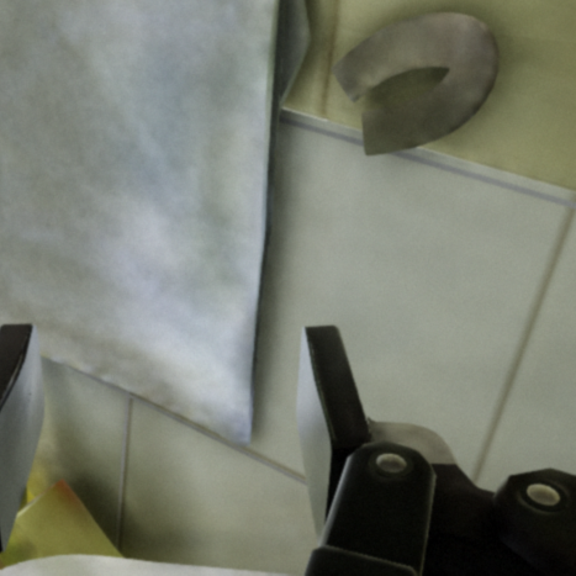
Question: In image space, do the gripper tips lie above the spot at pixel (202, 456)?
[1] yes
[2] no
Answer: [1] yes

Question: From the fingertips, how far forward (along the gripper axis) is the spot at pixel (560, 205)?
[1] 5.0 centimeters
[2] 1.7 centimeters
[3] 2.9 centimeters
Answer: [3] 2.9 centimeters

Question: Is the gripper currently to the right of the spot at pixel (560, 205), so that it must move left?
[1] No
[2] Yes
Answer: [1] No

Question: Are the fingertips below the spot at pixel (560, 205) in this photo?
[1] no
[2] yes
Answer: [2] yes

